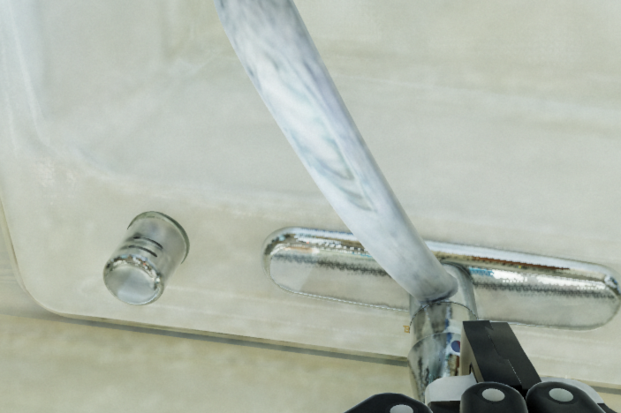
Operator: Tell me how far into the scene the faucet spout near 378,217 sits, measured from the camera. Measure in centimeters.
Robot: Looks like 29.4 centimeters.
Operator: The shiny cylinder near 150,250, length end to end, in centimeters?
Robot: About 6.8 centimeters.
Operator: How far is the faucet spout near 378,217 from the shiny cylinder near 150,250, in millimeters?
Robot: Just about 186 millimeters.
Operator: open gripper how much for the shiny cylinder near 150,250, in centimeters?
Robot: 4.1 centimeters
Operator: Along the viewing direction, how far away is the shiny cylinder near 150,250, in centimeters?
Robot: Estimated at 41.4 centimeters.
